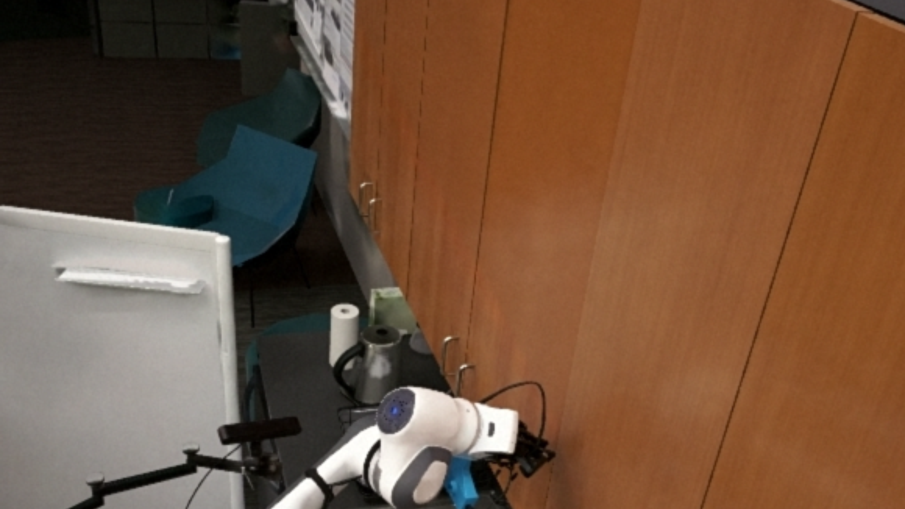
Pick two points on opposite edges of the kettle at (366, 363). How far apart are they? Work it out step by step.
Actual size ≈ 19.8 cm
Edges: (337, 360), (402, 367)
Apparent size = √((402 − 337)² + (367 − 360)²) = 65 px
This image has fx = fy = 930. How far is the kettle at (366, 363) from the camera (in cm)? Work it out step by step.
Depth = focal length × actual size ÷ apparent size = 930 × 19.8 ÷ 65 = 283.3 cm
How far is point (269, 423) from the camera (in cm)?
194.4
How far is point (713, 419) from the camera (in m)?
1.090
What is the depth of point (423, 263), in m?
2.209
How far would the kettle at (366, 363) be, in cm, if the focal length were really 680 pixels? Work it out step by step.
Depth = focal length × actual size ÷ apparent size = 680 × 19.8 ÷ 65 = 207.1 cm
